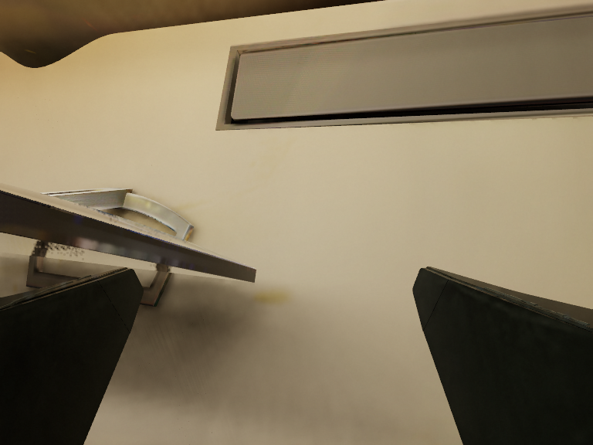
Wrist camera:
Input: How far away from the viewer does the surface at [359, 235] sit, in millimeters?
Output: 392 millimetres
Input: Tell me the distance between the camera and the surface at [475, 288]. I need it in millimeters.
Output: 78 millimetres
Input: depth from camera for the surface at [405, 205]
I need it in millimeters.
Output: 390 millimetres
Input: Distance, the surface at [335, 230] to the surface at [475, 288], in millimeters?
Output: 322 millimetres
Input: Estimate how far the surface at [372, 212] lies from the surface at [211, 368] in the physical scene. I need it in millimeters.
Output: 242 millimetres
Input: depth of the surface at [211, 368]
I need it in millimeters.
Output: 388 millimetres
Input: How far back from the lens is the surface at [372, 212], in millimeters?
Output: 397 millimetres
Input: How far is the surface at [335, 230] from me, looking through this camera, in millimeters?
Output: 400 millimetres
